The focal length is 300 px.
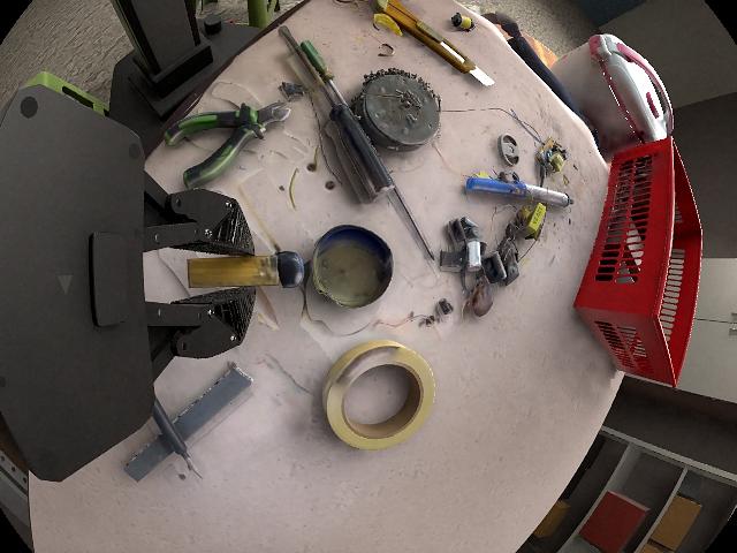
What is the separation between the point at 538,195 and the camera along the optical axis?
0.955ft

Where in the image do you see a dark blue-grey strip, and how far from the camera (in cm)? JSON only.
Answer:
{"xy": [234, 383], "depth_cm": 20.6}

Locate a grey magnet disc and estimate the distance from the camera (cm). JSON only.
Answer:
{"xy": [386, 107], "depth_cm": 22.7}

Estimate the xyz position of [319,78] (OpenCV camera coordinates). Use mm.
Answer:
(-43, -174, 222)

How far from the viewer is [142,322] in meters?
0.06

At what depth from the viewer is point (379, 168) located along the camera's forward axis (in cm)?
22.6

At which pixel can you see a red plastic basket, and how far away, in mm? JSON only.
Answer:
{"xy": [612, 309], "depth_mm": 276}

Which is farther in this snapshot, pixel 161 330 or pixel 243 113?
pixel 243 113

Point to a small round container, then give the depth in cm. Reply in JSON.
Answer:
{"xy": [335, 266], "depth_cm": 23.5}

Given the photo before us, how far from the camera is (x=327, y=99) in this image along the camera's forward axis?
0.741ft

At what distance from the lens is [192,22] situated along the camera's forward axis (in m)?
0.42

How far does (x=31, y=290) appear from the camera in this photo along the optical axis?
30 millimetres

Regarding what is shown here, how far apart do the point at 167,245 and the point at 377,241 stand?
0.17 m

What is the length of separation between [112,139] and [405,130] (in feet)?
0.74

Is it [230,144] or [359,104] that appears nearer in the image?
[230,144]

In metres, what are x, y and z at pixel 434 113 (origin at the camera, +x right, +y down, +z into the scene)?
(0.061, -0.149, 0.242)

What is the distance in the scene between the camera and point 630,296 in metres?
0.26

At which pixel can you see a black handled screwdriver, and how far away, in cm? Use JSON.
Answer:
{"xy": [346, 128], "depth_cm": 22.1}

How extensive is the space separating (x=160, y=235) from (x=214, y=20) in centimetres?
94.3

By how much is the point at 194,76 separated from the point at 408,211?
762mm

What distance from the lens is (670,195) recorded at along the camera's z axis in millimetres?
241

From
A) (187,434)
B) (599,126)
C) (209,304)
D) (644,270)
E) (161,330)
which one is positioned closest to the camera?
(161,330)
